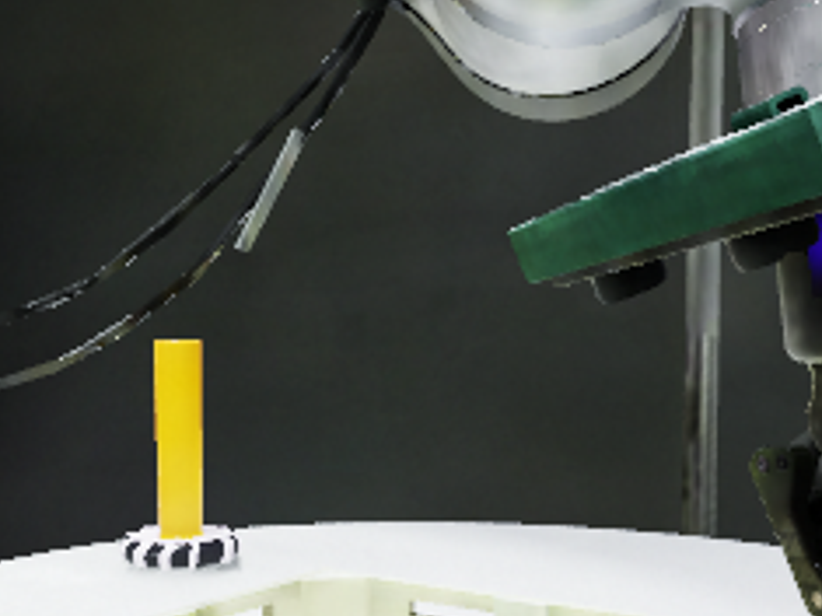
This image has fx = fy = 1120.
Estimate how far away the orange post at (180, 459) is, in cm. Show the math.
Actual size ≈ 19.0 cm
Edges: (180, 340), (180, 570)
Apparent size = 570 − 340 = 230 px
Distance from the camera = focal length × actual size / apparent size = 1120 × 19.0 / 230 = 92.5 cm
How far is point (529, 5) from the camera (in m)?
0.324
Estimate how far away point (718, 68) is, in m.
1.565
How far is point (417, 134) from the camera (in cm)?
175.0
